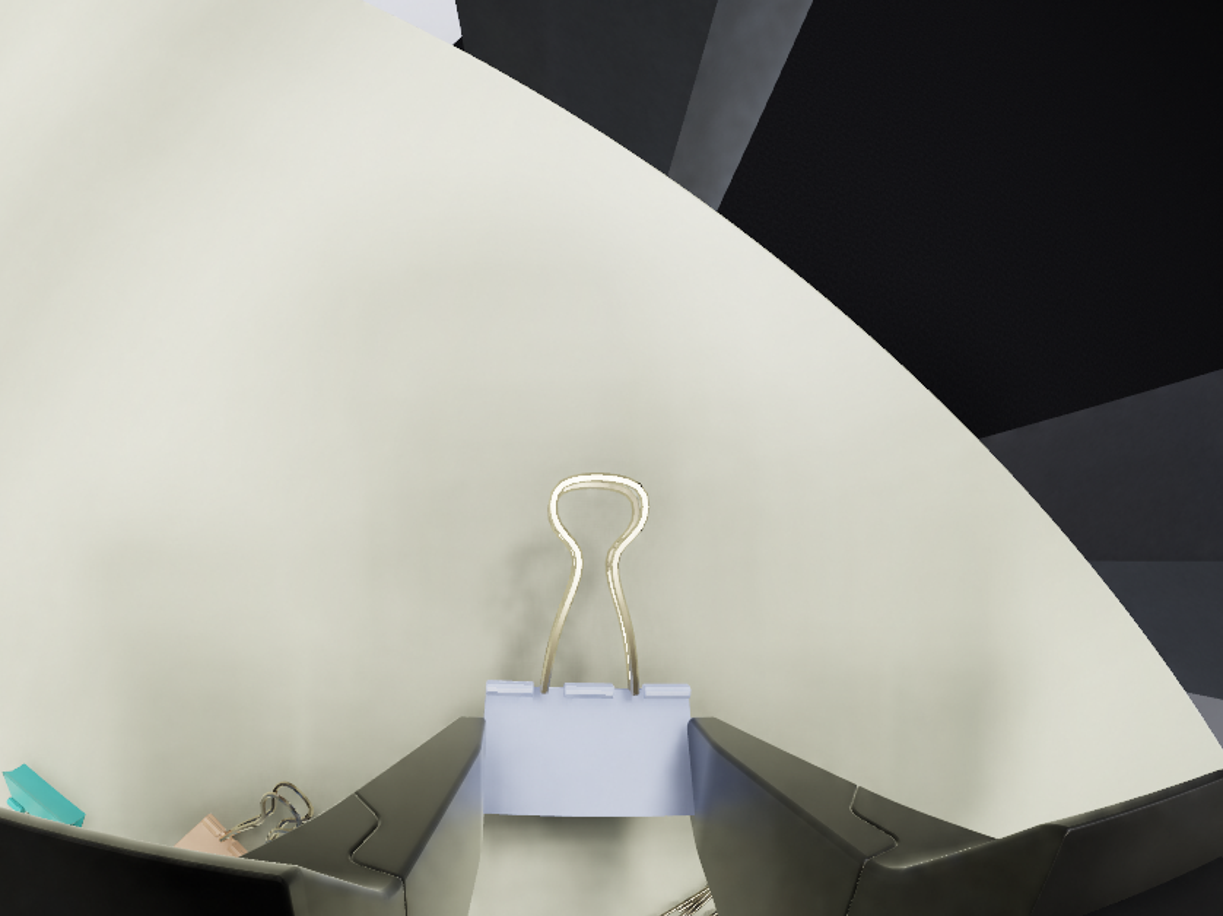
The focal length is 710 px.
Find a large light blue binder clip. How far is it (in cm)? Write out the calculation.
Pixel: (546, 753)
Opposite edges: (588, 472), (588, 816)
Size in pixels = 816 − 472 = 344 px
Physical size ≈ 5.3 cm
Depth = focal length × physical size ÷ size in pixels = 710 × 5.3 ÷ 344 = 10.9 cm
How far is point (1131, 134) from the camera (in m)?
0.83
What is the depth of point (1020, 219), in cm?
83.9
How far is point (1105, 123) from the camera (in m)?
0.83
